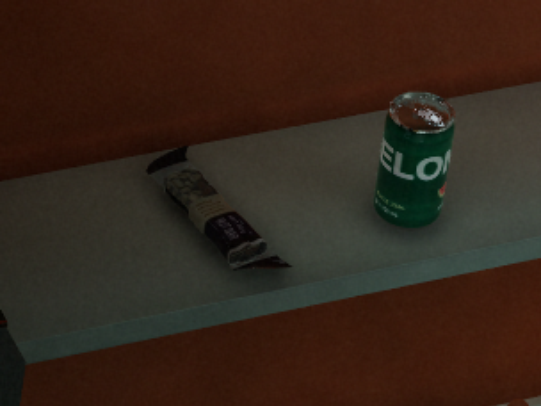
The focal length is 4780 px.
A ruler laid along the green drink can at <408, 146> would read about 0.4 feet.
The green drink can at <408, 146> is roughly 0.2 feet across.
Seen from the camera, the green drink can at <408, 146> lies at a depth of 12.7 feet.
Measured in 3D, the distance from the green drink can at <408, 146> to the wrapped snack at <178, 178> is 0.6 feet.
